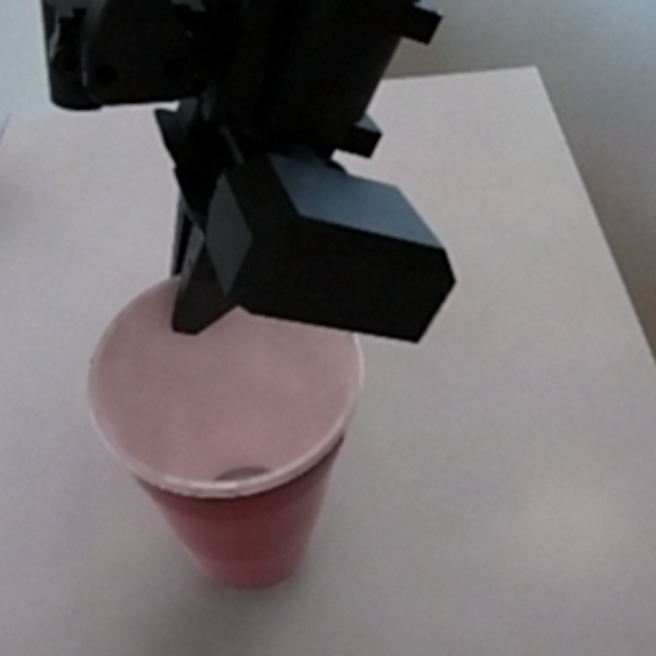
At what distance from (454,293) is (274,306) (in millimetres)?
282

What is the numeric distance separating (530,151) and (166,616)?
36.0cm

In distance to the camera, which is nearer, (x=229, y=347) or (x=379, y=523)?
(x=229, y=347)

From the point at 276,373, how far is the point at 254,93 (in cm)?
13.8

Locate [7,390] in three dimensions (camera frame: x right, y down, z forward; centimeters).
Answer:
(-17.5, 3.4, 45.0)

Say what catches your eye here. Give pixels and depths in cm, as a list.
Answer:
- cup (265, 424): 37.2 cm

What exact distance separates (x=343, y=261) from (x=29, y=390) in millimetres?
298

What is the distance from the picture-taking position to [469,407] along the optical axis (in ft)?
1.42

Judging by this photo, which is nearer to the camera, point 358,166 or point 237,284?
point 237,284

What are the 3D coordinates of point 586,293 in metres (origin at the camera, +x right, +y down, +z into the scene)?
(0.138, -0.020, 0.475)

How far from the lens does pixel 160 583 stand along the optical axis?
1.248 feet

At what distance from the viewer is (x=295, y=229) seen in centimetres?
20.2

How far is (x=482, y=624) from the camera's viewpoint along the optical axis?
36.6 centimetres

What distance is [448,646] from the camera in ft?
1.19

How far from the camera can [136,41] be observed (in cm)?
20.6

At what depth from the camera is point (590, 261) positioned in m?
0.49

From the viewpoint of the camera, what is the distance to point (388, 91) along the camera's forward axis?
60.6 cm

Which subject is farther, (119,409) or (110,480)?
(110,480)
